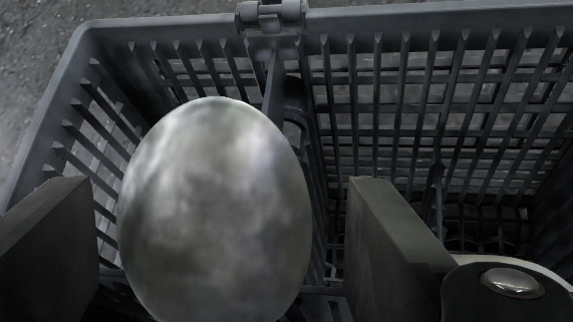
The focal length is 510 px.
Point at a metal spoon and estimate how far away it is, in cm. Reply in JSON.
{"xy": [207, 270], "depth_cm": 8.7}
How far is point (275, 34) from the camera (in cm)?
13.8
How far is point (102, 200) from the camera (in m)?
0.265
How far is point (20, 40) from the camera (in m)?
0.332
